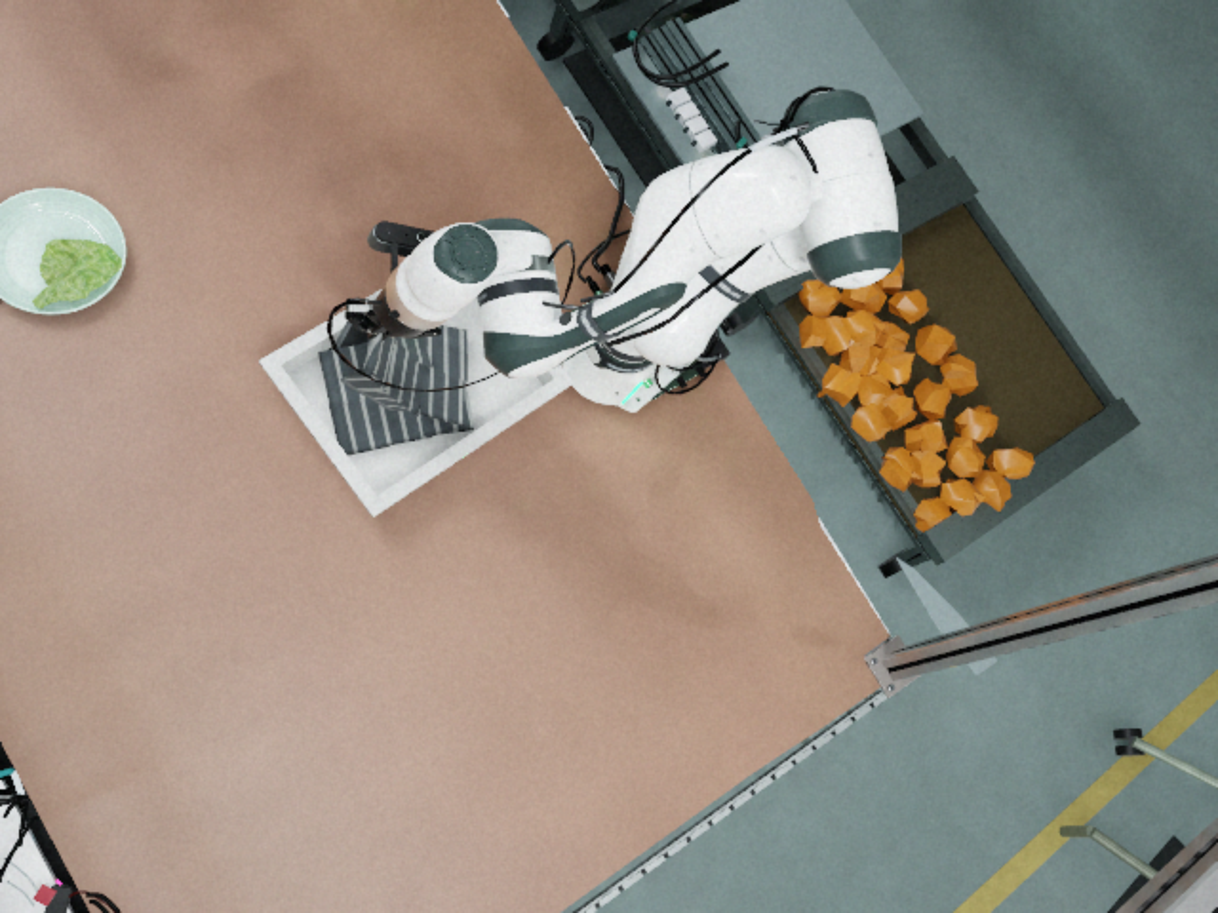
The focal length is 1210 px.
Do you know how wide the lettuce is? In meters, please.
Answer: 0.10
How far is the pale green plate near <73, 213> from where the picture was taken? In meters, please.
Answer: 1.78
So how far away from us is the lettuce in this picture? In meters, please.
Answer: 1.76
